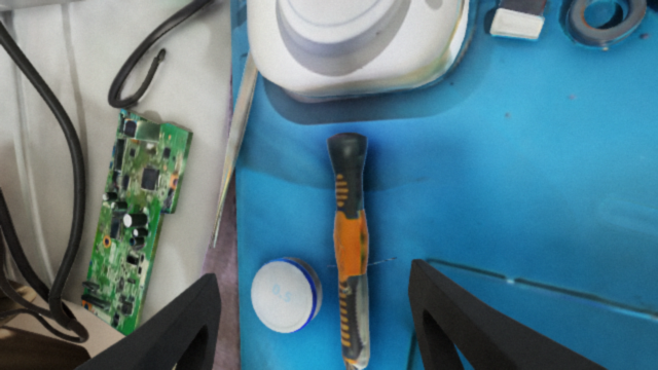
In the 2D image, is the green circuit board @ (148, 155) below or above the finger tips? above
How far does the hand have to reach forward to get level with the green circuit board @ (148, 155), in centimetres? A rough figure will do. 13
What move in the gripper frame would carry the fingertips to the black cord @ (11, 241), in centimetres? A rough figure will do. left by 21 / down by 8 / forward by 13
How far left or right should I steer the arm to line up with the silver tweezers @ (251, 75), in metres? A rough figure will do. left by 0.03
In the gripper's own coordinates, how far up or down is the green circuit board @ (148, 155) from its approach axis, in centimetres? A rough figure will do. down by 1
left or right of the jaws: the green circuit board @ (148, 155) left
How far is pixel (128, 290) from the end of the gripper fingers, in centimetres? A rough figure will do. 18
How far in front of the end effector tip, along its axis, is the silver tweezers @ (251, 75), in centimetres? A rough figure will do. 11
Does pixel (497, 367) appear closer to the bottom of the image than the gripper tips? yes
